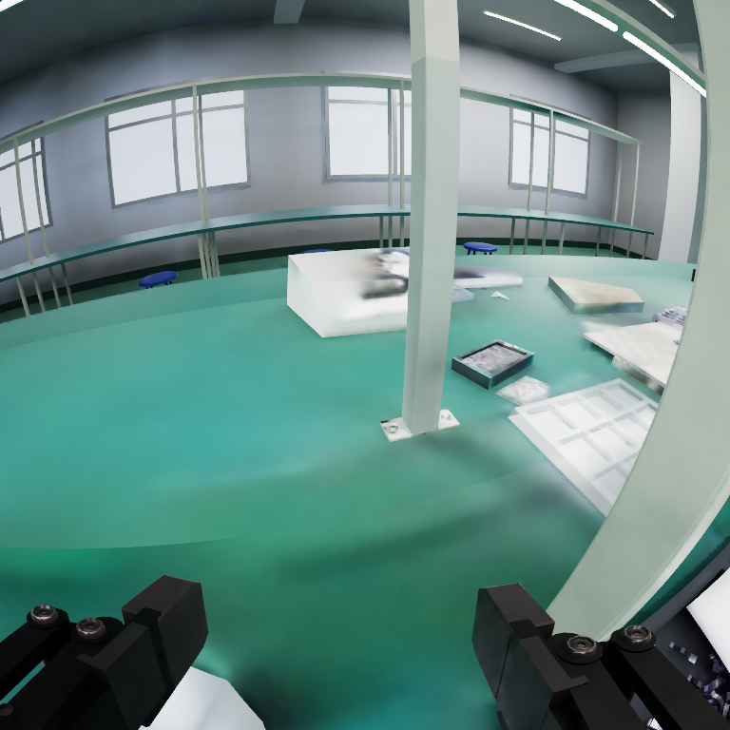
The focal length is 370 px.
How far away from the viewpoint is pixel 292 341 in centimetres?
66.8

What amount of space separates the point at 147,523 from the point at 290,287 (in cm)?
59.6

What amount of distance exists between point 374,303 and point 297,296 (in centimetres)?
17.7

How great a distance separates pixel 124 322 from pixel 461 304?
836mm

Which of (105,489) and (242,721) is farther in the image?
(105,489)

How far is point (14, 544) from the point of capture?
0.24m

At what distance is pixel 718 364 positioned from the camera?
0.08 m

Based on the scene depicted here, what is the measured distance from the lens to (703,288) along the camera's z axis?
8.0 centimetres

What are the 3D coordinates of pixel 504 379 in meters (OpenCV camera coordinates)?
(0.209, 0.022, 0.533)

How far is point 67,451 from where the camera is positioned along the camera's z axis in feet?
1.26

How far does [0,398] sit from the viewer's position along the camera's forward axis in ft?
1.59

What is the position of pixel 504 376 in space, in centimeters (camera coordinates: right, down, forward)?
(20.8, 1.8, 52.9)

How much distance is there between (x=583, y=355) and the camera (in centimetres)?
60.4

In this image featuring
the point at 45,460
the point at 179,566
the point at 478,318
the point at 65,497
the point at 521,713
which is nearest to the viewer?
the point at 521,713

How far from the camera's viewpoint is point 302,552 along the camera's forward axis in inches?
11.42

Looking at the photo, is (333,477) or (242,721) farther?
(333,477)

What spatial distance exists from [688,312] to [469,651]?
254 millimetres
